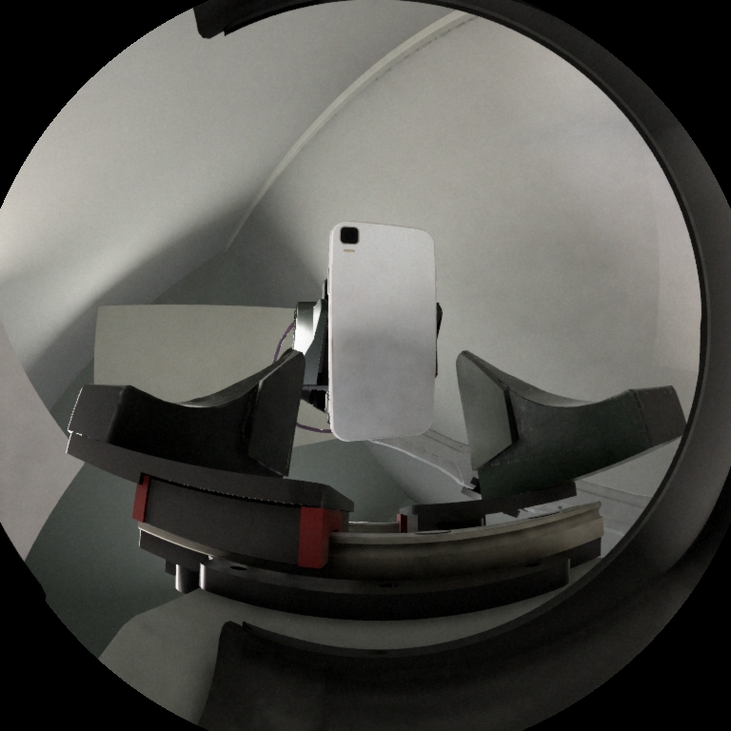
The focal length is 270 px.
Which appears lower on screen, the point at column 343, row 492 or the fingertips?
the point at column 343, row 492
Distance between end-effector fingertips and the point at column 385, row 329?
3.7cm
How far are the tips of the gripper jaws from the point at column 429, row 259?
8.3cm
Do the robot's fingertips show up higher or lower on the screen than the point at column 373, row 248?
lower
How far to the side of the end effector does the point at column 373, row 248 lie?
left 0.3cm
